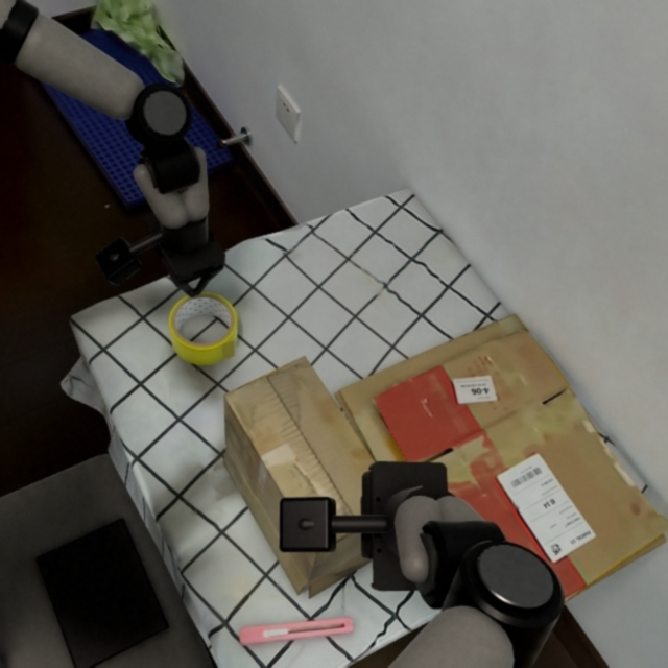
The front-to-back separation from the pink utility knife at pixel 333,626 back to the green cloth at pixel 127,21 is 116 centimeters.
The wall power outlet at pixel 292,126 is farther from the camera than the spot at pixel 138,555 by 33 centimeters.
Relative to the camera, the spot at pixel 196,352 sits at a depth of 107 centimeters.
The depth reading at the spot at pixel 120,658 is 121 centimeters.
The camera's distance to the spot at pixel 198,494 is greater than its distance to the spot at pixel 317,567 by 16 centimeters.
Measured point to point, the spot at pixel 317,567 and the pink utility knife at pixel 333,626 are 13 centimeters apart.
